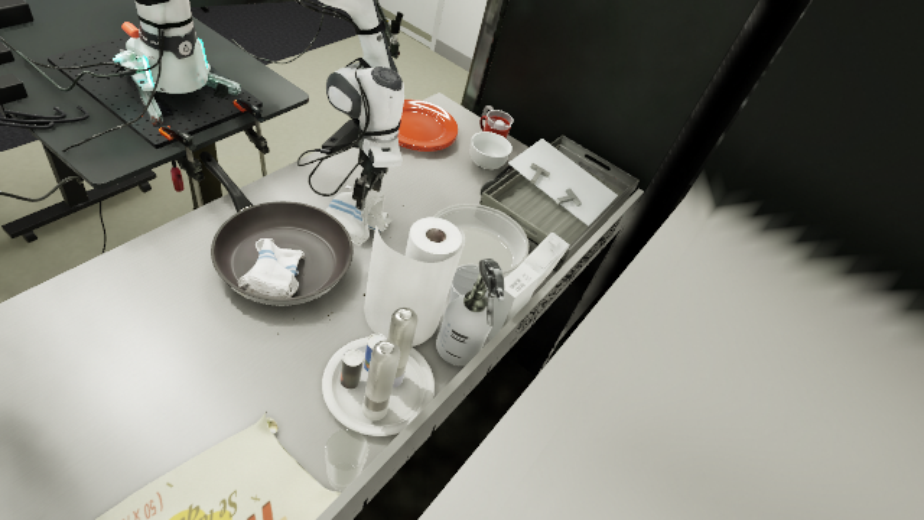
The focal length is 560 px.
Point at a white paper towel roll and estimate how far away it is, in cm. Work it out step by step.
Location: (430, 256)
Edges: (369, 263), (448, 289)
Apparent size = √((448 - 369)² + (289 - 263)²) = 83 px
Actual size ≈ 17.1 cm
Depth = focal length × actual size / apparent size = 560 × 17.1 / 83 = 115.4 cm
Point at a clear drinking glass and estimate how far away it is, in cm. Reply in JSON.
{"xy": [341, 448], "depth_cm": 101.7}
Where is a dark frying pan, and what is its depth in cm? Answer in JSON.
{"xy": [230, 265], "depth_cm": 130.4}
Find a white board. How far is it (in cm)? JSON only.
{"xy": [552, 163], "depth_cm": 172.5}
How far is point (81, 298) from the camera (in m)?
1.174
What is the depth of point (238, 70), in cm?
160.6
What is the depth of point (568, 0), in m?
1.639
